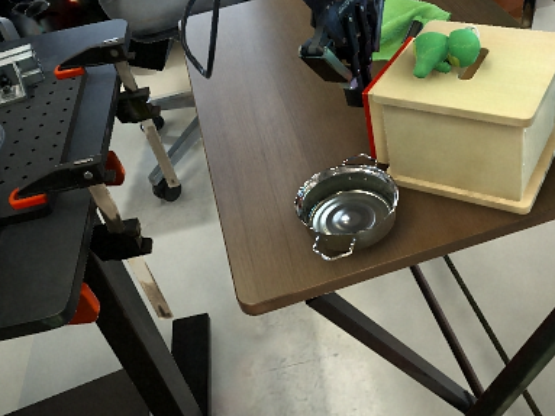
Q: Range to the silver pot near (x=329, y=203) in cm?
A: About 66.7cm.
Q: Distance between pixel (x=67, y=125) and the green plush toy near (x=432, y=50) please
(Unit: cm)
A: About 45.6cm apart.
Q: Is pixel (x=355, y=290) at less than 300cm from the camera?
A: yes
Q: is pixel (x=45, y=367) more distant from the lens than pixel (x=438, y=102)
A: yes
